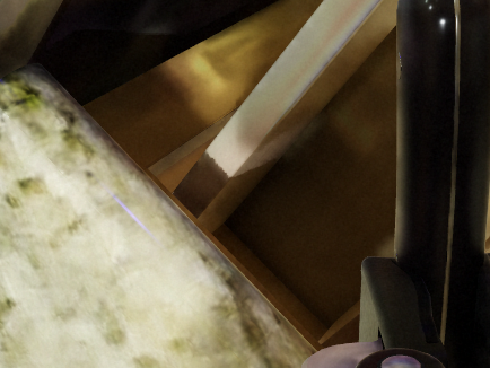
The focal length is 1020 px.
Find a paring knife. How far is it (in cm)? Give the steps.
Pixel: (458, 70)
Opposite edges: (396, 184), (489, 185)
Size in the image = sqrt((489 - 396)^2 + (185 - 184)^2) = 93 px
Actual size: about 1.4 cm
Distance from the camera = focal length * actual size / size in the image = 1020 * 1.4 / 93 = 15.4 cm
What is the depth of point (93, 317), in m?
0.29
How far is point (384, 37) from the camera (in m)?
0.39
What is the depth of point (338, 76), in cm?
36.8
